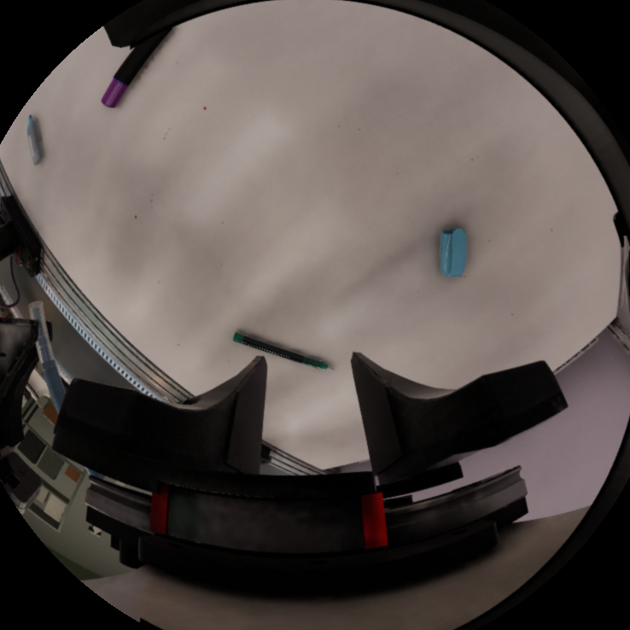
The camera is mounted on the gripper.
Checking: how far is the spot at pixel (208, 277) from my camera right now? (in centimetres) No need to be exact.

Its depth is about 24 centimetres.

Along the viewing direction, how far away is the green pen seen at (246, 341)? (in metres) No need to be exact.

I'd estimate 0.27 metres.

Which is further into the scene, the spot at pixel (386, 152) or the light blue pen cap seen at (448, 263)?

The light blue pen cap seen at (448, 263) lies farther out.

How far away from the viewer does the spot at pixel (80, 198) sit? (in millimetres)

The depth is 188 millimetres.

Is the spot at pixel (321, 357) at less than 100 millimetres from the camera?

No.

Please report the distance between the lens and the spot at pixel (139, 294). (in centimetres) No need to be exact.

Estimated at 26 centimetres.

